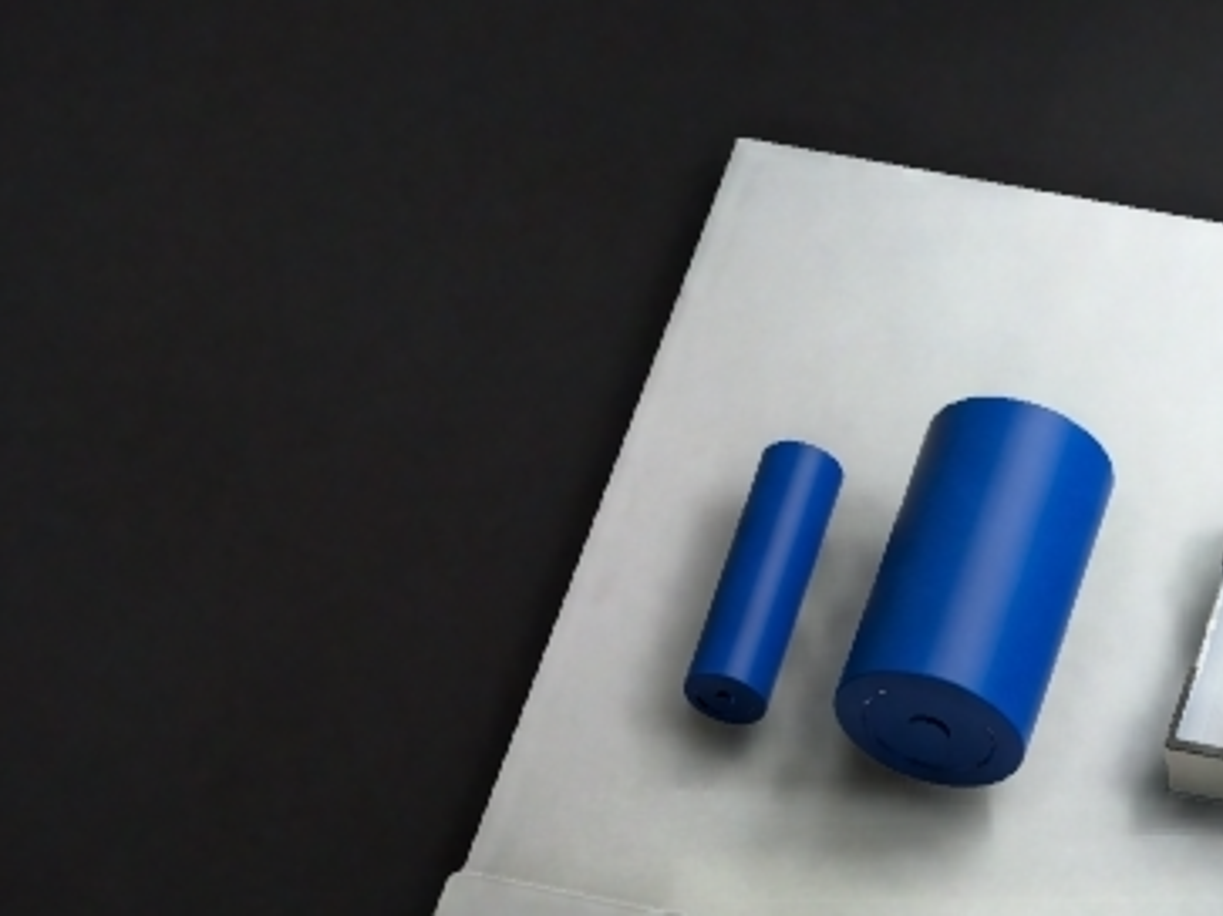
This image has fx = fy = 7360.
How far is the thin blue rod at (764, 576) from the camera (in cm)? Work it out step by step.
True size ~ 5.1 cm
Opposite edges: (717, 720), (809, 444)
Size in the image = sqrt((809 - 717)**2 + (720 - 444)**2) = 291 px
Distance = focal length * true size / size in the image = 7360 * 5.1 / 291 = 129.0 cm
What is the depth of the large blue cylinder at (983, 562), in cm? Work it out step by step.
True size ~ 6.6 cm
Opposite edges: (912, 777), (1036, 404)
Size in the image = sqrt((1036 - 912)**2 + (777 - 404)**2) = 393 px
Distance = focal length * true size / size in the image = 7360 * 6.6 / 393 = 123.6 cm
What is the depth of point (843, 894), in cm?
121.7
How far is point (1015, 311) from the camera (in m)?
1.287
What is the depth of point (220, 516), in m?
1.280
